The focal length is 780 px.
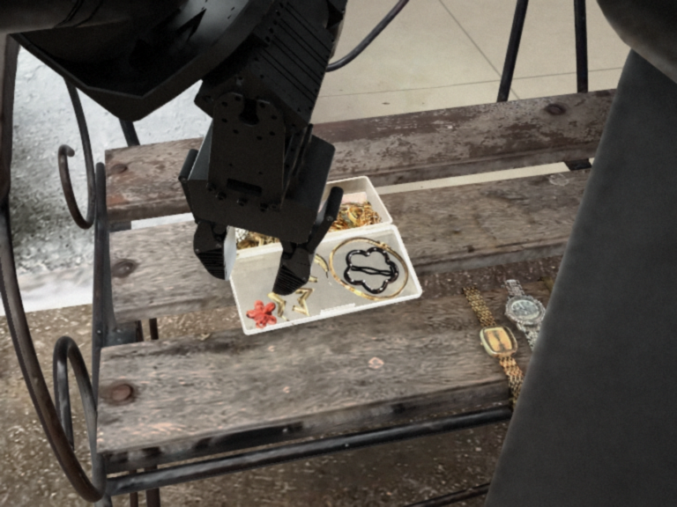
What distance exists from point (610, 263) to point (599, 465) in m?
0.082

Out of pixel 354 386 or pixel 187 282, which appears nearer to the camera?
pixel 354 386

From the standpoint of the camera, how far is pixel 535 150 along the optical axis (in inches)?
32.76

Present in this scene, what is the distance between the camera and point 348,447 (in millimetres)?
579

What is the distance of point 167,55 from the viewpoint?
0.391m

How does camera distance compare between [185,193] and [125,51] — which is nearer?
[125,51]

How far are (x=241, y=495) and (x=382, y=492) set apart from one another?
0.188 meters

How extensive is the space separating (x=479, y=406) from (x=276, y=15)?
88.5cm

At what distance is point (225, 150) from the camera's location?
39.7 centimetres

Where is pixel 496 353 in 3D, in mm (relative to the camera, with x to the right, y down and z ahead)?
(124, 78, 609)

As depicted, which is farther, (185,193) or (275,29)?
(185,193)

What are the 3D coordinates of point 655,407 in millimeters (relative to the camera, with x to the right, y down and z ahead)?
(104, 51, 255)

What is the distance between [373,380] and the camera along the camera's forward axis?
592 mm

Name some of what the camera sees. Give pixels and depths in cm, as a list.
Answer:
- coral flower charm (260, 313): 62.3 cm
- black flower clip (352, 253): 66.6 cm
- gold bangle (380, 245): 67.4 cm
- gold watch (494, 341): 62.0 cm

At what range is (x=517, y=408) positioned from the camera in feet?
1.217

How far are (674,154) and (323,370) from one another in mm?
404

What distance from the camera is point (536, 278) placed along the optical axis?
136.2 centimetres

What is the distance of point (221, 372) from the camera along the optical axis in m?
0.593
